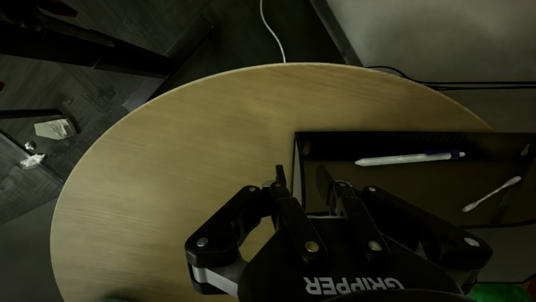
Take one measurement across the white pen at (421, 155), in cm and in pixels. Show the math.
Physical size ≈ 14.4 cm
Edges: (354, 162), (464, 152)
Size in the image = √((464 − 354)² + (162 − 152)²) = 110 px
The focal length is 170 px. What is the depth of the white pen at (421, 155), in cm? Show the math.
Distance = focal length × physical size / size in the image = 170 × 14.4 / 110 = 22.3 cm
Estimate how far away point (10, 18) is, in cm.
22.0
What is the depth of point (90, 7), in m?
0.792
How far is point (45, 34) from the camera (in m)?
0.249
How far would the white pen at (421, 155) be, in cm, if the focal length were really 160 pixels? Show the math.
Distance = focal length × physical size / size in the image = 160 × 14.4 / 110 = 20.9 cm
